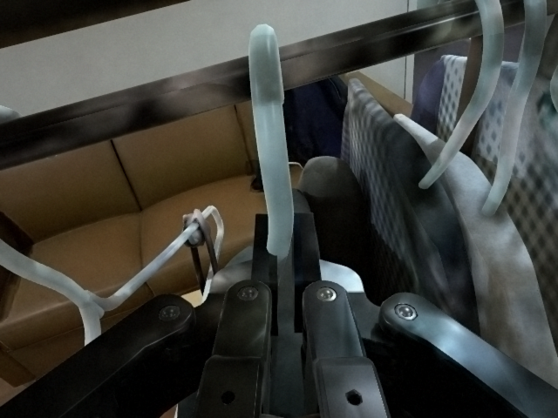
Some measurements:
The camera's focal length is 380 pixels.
Along where the gripper points, the separation between its tips and the checkered garment at [404, 252] is 10 centimeters.
Relative to the end effector, the checkered garment at [404, 252] falls on the right.
Measured from the fingertips, the clothes rack at [181, 102] is 6 centimeters away.
